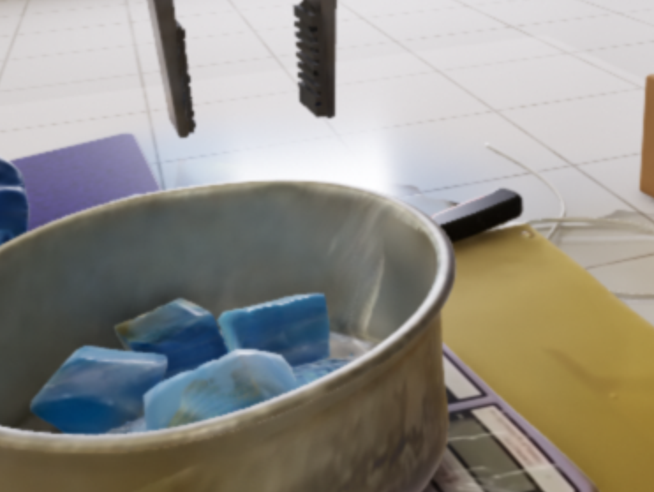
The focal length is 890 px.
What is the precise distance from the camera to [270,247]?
1.416 feet

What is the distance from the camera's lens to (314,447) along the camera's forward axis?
10.81 inches

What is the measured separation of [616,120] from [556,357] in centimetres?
113.5

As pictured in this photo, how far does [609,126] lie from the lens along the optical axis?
147.2 centimetres

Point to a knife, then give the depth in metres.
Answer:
[485, 207], 0.592 metres

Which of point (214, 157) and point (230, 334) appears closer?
point (230, 334)

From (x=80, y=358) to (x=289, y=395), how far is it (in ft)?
0.418

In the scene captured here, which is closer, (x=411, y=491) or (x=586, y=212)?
(x=411, y=491)

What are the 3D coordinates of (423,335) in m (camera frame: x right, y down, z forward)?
(0.033, 0.030, 0.302)

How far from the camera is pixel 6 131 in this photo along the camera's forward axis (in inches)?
67.38

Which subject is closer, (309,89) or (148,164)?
(309,89)

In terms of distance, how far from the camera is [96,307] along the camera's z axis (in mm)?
421

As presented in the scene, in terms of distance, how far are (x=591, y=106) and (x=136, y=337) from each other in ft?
4.372

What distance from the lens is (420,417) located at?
0.310 m

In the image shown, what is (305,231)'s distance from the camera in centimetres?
42.2

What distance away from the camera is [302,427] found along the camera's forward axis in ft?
0.883

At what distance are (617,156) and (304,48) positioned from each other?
1116mm

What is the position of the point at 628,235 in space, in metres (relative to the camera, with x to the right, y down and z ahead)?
(0.383, -0.013, 1.104)
